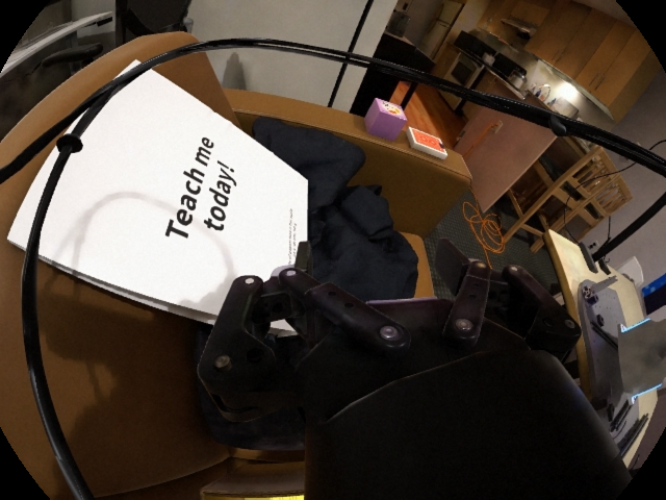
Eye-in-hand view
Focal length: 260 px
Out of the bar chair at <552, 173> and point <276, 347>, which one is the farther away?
The bar chair at <552, 173>

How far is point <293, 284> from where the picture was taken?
10.7cm

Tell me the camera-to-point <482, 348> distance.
7.1cm

